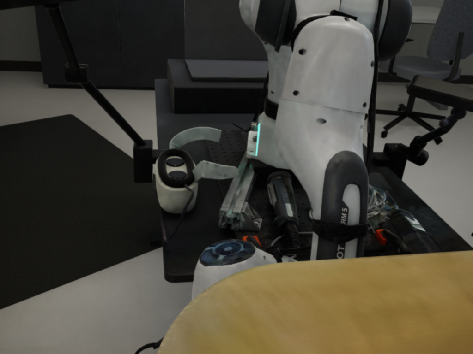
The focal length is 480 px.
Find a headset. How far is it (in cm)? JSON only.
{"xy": [174, 178], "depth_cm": 97.4}
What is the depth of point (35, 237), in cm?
206.4
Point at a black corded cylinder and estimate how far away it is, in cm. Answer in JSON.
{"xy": [277, 190], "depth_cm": 97.7}
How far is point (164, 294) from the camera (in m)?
1.803
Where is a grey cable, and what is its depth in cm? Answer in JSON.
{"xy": [374, 202], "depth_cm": 94.0}
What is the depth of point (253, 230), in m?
0.921
